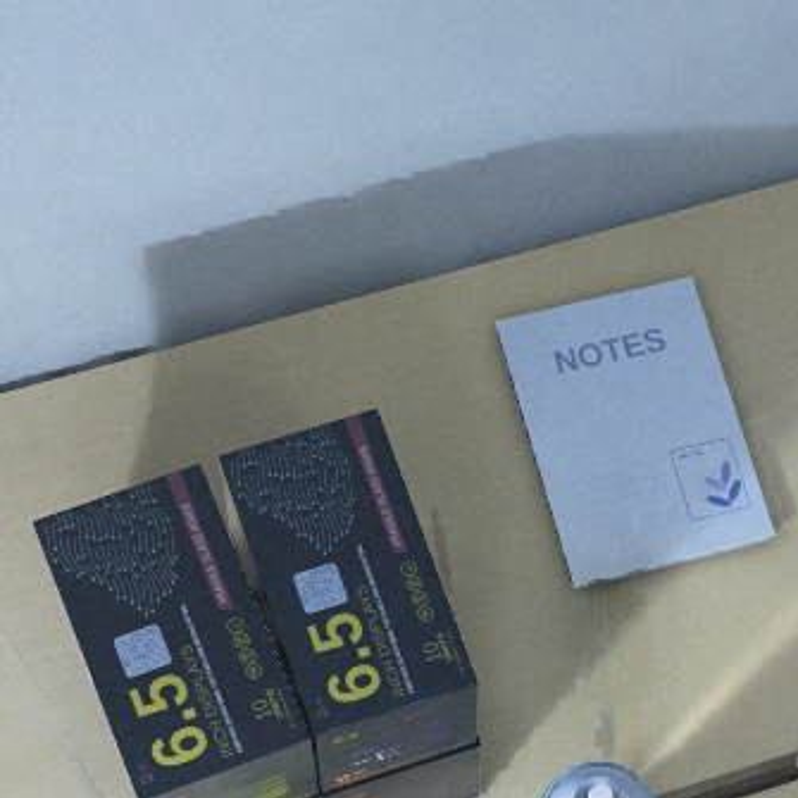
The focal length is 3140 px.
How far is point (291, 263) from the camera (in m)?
1.927
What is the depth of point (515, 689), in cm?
189.2
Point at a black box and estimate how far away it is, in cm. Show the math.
Location: (179, 703)
Endpoints: (93, 688), (264, 624)
Apparent size = sqrt((264 - 93)^2 + (688 - 624)^2) = 183 px
True size: about 9.6 cm
Depth = focal length * true size / apparent size = 3140 * 9.6 / 183 = 164.7 cm
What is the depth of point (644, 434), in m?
1.955
